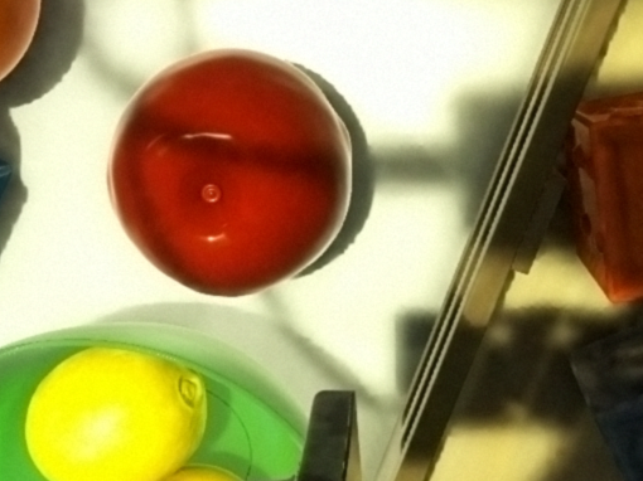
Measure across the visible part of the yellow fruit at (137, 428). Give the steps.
True size ≈ 5.8 cm
Edges: (27, 410), (201, 439)
Size in pixels = sqrt((201 - 27)^2 + (439 - 410)^2) = 176 px
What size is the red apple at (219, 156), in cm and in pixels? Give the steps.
True size ≈ 6.9 cm
Edges: (160, 72), (299, 271)
Size in pixels = sqrt((299 - 160)^2 + (271 - 72)^2) = 243 px
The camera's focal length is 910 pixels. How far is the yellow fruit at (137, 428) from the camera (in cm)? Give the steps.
Distance from the camera = focal length * true size / size in pixels = 910 * 5.8 / 176 = 30.0 cm
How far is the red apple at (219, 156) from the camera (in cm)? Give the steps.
Distance from the camera = focal length * true size / size in pixels = 910 * 6.9 / 243 = 25.8 cm
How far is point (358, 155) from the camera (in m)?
0.314
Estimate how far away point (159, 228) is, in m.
0.252
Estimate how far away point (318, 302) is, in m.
0.331
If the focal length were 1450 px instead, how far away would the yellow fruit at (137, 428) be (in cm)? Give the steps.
Distance from the camera = focal length * true size / size in pixels = 1450 * 5.8 / 176 = 47.8 cm
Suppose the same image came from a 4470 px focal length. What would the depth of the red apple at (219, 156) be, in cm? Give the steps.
Distance from the camera = focal length * true size / size in pixels = 4470 * 6.9 / 243 = 126.9 cm
